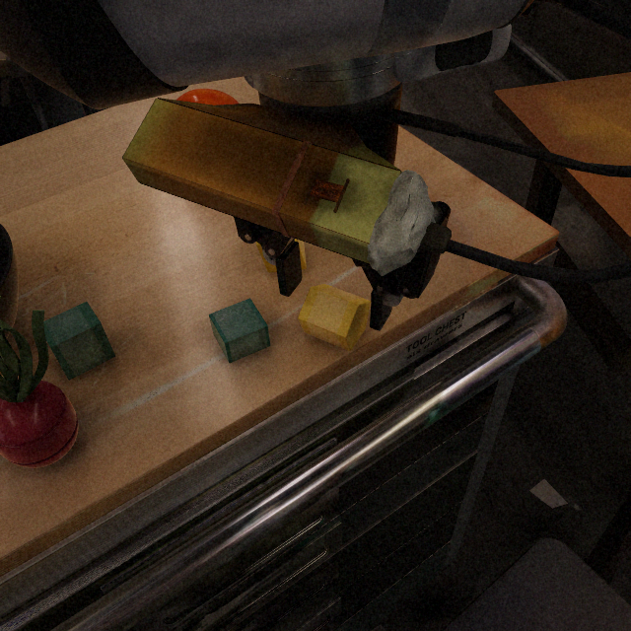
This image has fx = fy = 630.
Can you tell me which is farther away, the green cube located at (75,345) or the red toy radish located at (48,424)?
the green cube
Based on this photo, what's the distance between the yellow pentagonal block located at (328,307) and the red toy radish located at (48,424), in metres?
approximately 0.199 m
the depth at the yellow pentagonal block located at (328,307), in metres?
approximately 0.450 m
